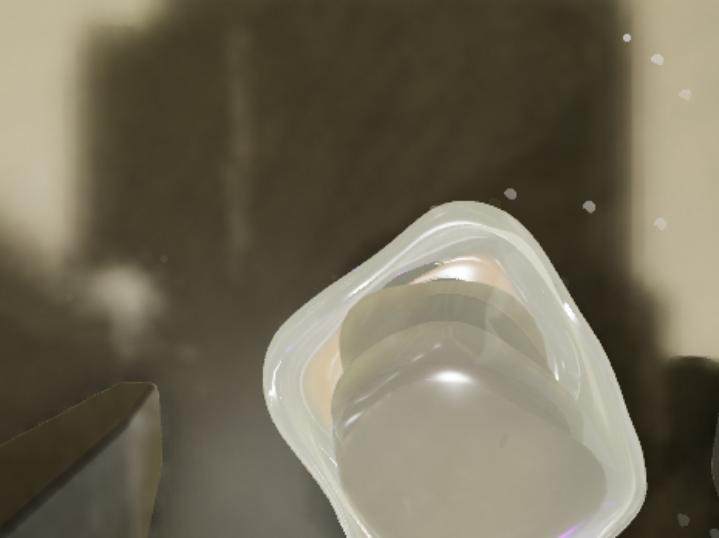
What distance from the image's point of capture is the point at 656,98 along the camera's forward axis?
13.1cm

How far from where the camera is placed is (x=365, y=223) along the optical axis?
128mm

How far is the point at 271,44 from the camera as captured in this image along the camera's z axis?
0.129m

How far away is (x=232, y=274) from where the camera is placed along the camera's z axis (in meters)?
0.127

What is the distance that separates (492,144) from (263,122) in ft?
0.098

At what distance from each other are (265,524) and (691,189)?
70mm

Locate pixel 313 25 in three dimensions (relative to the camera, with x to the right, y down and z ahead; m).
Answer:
(-0.006, -0.032, 0.130)

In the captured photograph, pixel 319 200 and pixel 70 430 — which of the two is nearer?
pixel 70 430

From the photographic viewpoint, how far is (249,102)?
12.9cm

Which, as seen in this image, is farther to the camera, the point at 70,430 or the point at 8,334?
the point at 8,334

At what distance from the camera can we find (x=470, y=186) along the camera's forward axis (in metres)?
0.129

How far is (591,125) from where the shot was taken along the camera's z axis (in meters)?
0.130

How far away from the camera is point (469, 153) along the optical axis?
0.424ft

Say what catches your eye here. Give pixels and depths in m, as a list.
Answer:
- clear plastic food container [497,487]: 0.099 m

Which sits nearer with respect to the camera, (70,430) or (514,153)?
(70,430)

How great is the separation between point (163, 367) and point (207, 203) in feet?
0.071

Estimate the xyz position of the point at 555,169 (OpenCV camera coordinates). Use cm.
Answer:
(2.6, -1.3, 12.9)
